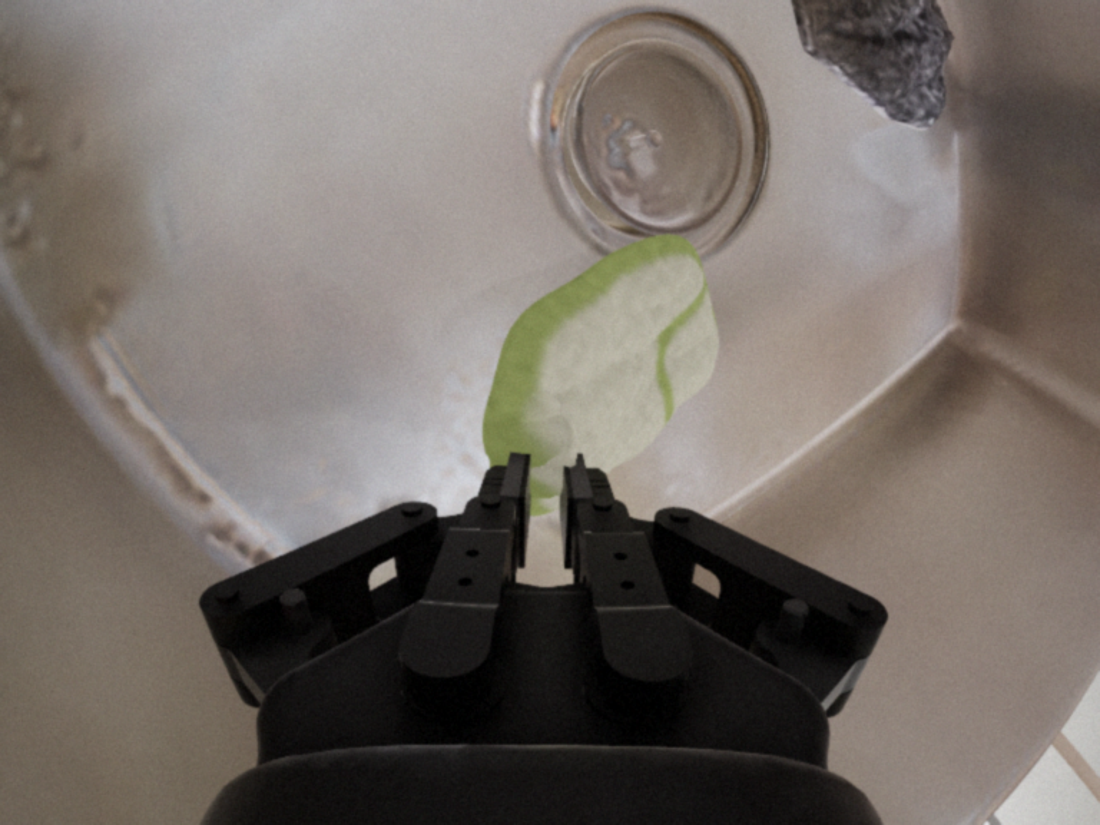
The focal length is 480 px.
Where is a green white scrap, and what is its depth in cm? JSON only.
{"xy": [619, 370], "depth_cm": 16.8}
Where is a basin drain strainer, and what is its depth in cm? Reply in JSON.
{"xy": [656, 103], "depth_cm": 18.4}
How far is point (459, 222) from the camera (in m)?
0.153
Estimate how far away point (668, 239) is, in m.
0.178
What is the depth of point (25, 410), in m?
0.079
